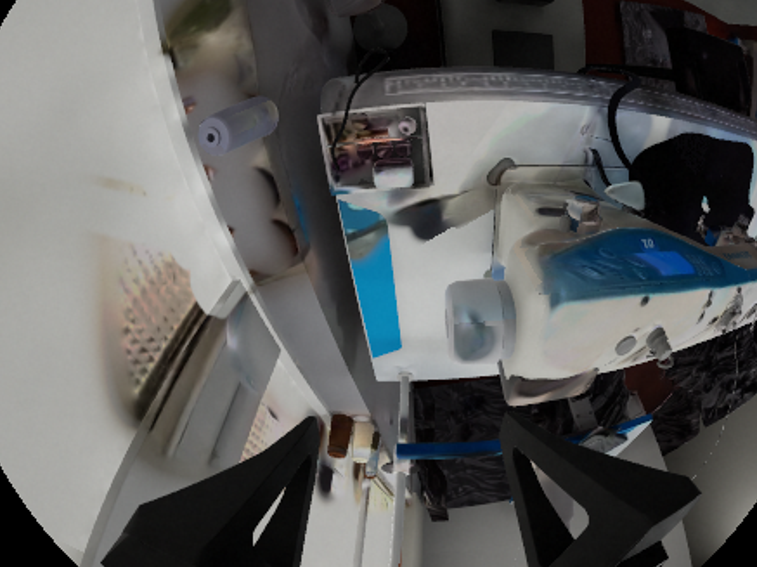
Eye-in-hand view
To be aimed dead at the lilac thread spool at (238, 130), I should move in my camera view up.
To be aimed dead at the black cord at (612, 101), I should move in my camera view up.
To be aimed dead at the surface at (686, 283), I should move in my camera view up.
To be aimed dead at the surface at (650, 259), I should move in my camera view up.
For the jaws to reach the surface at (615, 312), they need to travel 16.2 cm right, 0.2 cm up and 8.6 cm forward.
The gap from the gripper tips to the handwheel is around 14.7 cm.
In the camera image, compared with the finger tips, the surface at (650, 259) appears higher.
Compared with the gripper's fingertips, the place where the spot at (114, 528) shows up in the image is lower.
